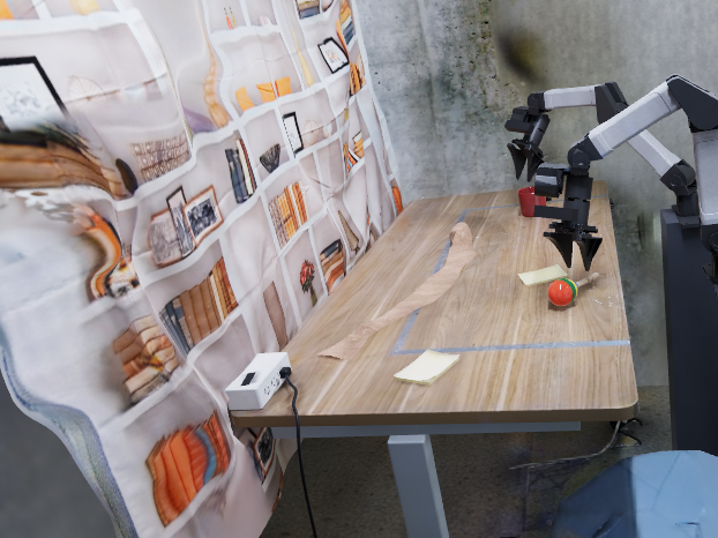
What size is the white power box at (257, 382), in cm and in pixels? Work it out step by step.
Real size: about 15.4 cm
Edges: (233, 410), (286, 352)
Apparent size = sqrt((286 - 233)^2 + (410 - 352)^2) = 79 px
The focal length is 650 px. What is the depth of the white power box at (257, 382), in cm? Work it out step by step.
Distance from the camera = focal length * real size / apparent size = 650 * 15.4 / 79 = 126.7 cm
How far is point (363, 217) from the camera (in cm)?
200.0
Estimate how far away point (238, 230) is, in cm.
128.3
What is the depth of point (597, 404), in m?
1.04
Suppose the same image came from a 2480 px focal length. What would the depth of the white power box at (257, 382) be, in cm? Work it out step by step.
Distance from the camera = focal length * real size / apparent size = 2480 * 15.4 / 79 = 483.4 cm
